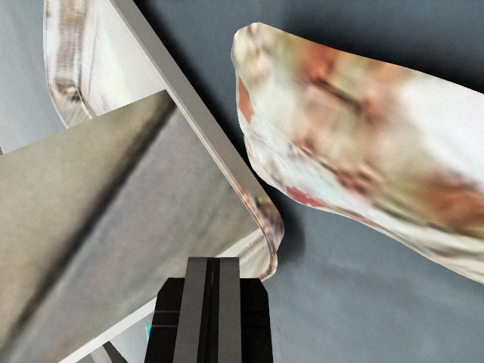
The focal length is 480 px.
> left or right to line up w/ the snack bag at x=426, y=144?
Right
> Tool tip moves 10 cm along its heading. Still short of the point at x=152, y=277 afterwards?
No
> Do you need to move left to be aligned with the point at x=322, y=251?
No
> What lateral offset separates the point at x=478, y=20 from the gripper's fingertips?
Right by 8.5 cm
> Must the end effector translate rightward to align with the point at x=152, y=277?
No
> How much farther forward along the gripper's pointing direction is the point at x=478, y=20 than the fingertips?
7.5 cm
